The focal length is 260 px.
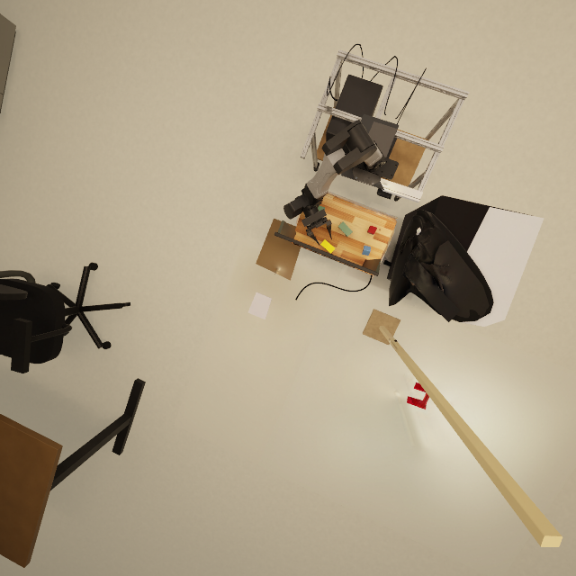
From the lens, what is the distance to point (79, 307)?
1.837 meters

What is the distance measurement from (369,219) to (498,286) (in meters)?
0.620

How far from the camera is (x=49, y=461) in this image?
1255 millimetres

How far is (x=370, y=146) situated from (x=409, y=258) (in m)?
0.547

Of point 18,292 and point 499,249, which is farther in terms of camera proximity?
point 18,292

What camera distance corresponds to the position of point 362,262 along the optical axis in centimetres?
113.8

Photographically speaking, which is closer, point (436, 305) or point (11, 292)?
point (436, 305)

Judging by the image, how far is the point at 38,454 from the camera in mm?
1260

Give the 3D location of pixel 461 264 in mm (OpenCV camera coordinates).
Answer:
(716, -99, 1080)

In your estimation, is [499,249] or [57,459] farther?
[57,459]

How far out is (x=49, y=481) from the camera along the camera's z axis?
1273 mm

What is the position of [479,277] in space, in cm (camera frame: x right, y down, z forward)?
(80.9, -4.4, 110.5)

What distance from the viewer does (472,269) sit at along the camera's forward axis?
1102 millimetres

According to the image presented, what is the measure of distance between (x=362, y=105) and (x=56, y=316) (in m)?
1.896

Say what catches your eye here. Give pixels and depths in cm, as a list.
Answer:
- black jacket (436, 262): 108.4 cm

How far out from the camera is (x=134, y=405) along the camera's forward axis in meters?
1.968

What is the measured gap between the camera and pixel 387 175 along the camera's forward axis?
105.6cm

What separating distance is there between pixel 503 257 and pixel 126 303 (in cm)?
221.4
